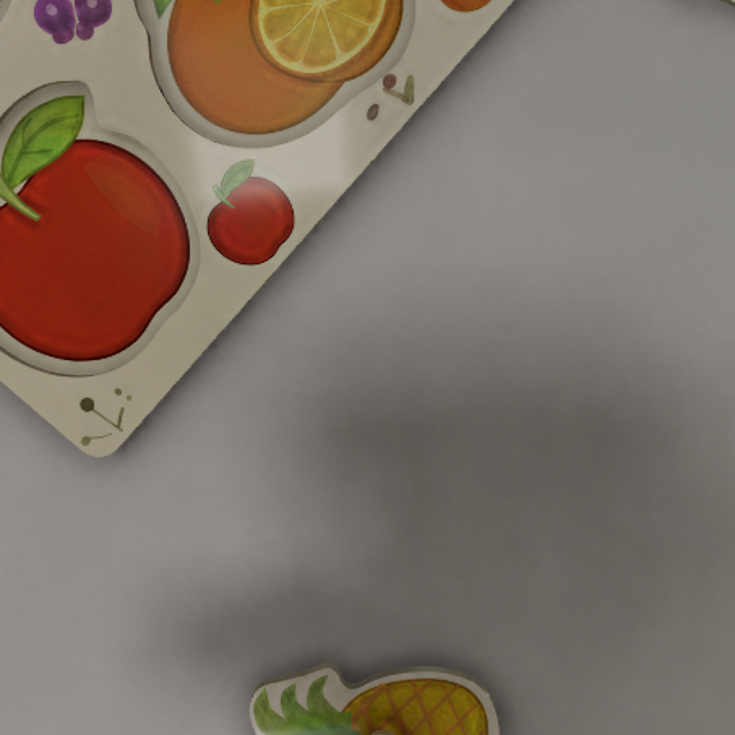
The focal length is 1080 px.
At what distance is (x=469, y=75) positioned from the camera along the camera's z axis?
27.1cm

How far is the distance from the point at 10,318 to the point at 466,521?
13.2 centimetres

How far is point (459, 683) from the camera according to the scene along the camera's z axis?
29.3 centimetres

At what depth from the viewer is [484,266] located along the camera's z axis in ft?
0.915

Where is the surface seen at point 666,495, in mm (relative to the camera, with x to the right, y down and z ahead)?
(79, 34, 288)

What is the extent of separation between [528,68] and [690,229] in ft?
0.191

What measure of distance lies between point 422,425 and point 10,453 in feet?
0.364

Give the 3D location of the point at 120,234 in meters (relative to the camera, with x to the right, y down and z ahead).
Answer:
(-0.064, -0.034, 0.276)

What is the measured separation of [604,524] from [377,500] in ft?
0.199

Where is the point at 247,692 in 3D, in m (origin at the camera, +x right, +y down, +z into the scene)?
(-0.033, 0.089, 0.299)

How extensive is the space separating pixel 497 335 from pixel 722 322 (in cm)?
5.8

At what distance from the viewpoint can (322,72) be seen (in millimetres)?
269

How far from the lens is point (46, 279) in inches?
10.94

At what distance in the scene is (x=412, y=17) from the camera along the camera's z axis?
0.873 feet

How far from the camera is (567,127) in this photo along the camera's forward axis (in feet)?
0.895

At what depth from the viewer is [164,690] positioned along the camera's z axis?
0.299m

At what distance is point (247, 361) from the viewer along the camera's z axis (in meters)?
0.284

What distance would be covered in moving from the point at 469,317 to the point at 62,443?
114mm
